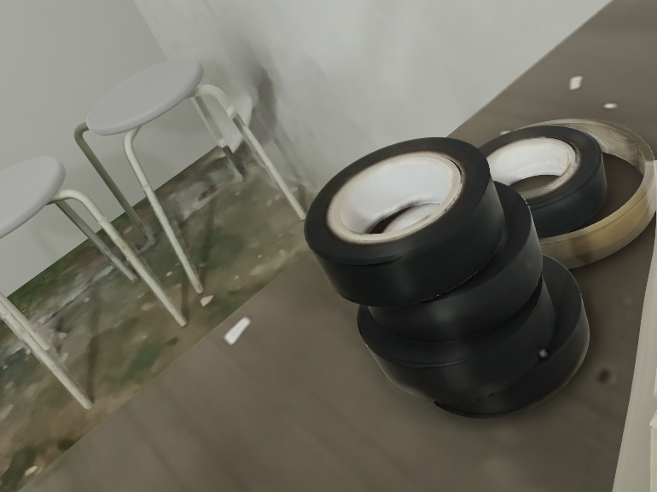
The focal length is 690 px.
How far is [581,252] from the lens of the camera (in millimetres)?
257

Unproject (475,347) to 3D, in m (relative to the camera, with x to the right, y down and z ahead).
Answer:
(0.044, 0.030, 0.203)

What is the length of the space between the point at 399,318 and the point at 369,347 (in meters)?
0.018

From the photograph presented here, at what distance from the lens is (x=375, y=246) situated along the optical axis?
19.5 centimetres

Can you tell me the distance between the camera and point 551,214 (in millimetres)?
271

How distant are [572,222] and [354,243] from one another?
118mm

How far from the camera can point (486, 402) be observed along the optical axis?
0.222 meters

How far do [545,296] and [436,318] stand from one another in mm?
39

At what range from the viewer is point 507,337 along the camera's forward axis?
0.201 metres

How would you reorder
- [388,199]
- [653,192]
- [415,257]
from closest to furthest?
[415,257] < [388,199] < [653,192]

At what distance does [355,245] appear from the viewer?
0.199 m

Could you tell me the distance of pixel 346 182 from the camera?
0.227 metres

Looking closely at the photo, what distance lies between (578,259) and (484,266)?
7.6 cm

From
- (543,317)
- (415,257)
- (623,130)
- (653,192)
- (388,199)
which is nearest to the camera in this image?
(415,257)

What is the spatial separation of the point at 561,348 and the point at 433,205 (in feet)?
0.205

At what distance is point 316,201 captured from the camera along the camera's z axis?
0.739 ft

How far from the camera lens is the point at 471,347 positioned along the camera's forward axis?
203 millimetres

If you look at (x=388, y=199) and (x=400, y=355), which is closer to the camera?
(x=400, y=355)

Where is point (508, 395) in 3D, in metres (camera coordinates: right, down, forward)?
(0.057, 0.048, 0.218)

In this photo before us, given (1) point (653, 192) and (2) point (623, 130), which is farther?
(2) point (623, 130)

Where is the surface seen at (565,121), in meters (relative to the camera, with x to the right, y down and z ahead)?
(0.108, -0.057, 0.310)

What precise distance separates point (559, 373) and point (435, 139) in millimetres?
86

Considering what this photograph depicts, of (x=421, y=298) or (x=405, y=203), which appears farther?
(x=405, y=203)
